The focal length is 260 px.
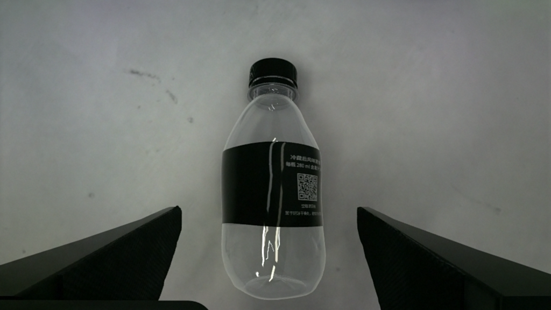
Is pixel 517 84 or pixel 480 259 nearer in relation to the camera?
pixel 480 259

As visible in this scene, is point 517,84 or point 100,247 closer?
point 100,247

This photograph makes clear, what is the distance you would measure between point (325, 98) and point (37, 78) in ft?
0.72

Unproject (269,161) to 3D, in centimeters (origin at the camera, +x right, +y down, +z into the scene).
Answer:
(-0.3, 0.3, 13.2)

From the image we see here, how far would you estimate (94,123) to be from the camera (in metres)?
0.20

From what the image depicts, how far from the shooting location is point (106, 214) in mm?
196

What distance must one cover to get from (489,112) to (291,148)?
0.540 feet

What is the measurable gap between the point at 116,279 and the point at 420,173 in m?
0.20

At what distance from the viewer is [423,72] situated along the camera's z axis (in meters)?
0.20

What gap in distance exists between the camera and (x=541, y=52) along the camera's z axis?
194 mm

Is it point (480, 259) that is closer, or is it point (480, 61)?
point (480, 259)

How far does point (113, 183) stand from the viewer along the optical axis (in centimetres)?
19.6

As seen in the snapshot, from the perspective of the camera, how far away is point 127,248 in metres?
0.09

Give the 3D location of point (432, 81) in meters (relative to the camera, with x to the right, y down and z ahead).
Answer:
(0.117, -0.055, 0.195)

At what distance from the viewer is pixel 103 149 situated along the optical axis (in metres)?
0.20

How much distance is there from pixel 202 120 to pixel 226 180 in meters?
0.07

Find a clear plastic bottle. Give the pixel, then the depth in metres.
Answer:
(260, 230), 0.125 metres

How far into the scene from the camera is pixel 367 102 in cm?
19.5
